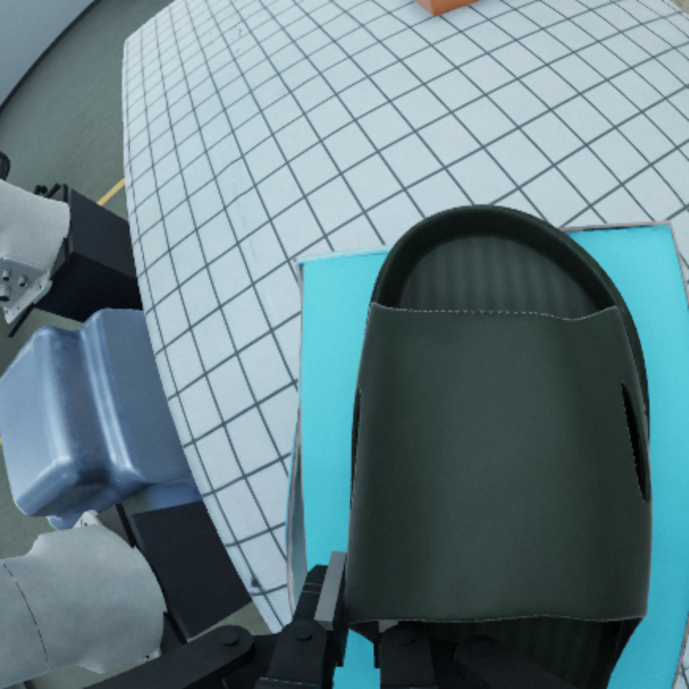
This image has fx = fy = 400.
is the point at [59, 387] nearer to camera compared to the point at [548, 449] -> no
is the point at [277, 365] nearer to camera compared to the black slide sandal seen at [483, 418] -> no
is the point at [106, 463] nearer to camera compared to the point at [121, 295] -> yes
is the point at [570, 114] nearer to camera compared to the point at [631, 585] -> no
